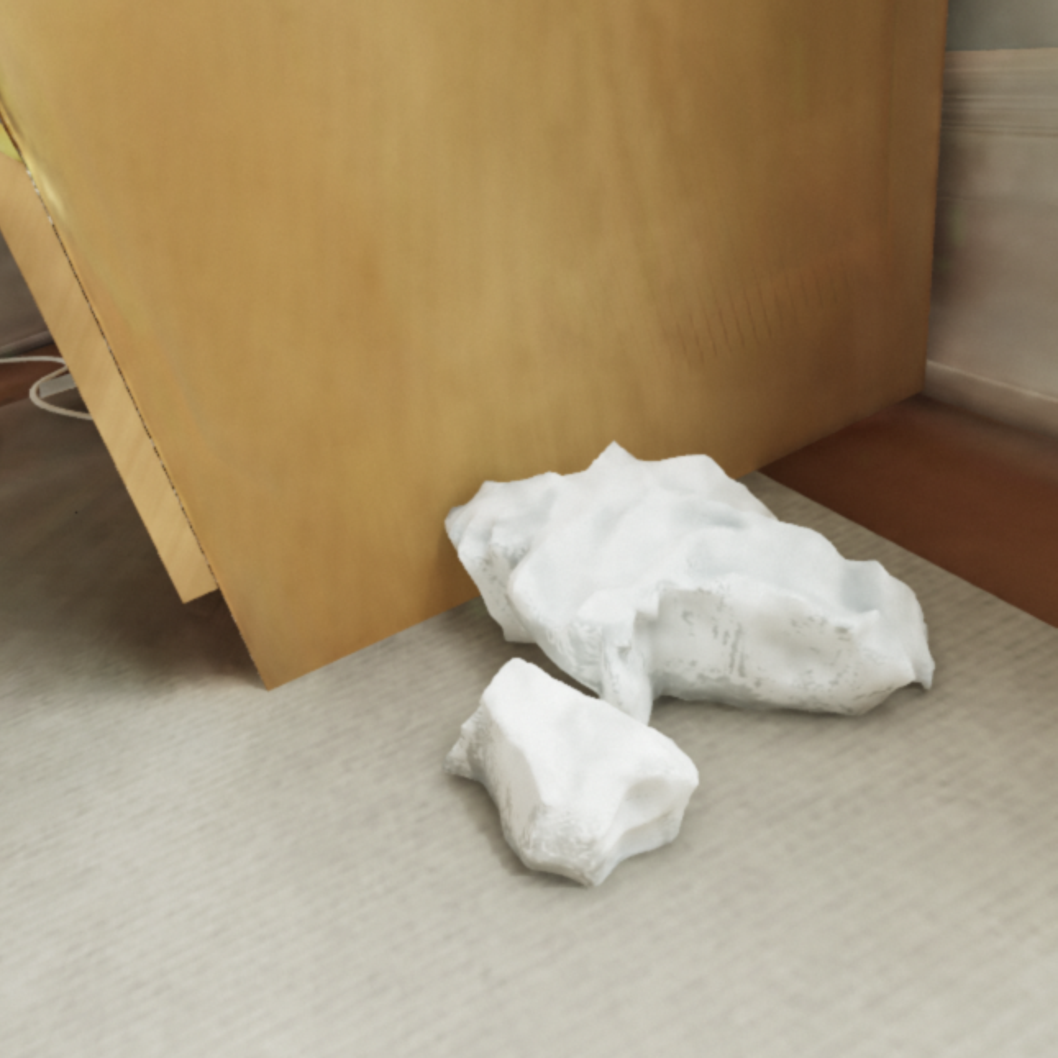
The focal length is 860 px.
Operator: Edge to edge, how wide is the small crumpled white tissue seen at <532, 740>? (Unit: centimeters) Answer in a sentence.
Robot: From the image, the width of the small crumpled white tissue seen at <532, 740> is estimated at 9.2 centimeters.
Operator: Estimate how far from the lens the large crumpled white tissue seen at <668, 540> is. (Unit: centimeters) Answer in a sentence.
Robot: The large crumpled white tissue seen at <668, 540> appears at a camera distance of 35.4 centimeters.
